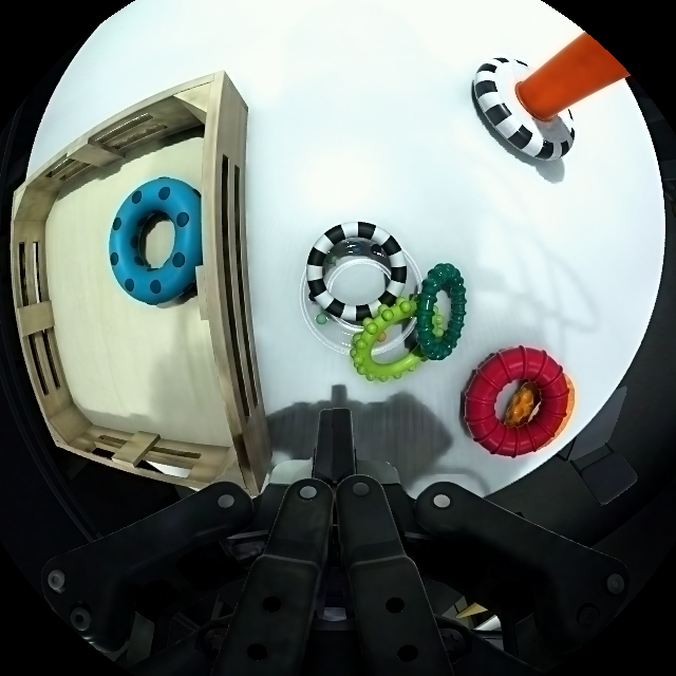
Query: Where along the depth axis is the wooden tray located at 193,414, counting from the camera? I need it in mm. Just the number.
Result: 215
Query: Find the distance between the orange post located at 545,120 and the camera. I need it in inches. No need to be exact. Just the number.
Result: 5
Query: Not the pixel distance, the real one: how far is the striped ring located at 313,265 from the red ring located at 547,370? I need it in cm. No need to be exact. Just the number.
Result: 19
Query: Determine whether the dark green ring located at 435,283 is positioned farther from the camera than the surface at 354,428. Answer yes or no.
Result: No.
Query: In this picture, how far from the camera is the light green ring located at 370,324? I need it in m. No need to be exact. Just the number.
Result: 0.15
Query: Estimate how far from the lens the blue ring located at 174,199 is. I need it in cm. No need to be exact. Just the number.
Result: 14
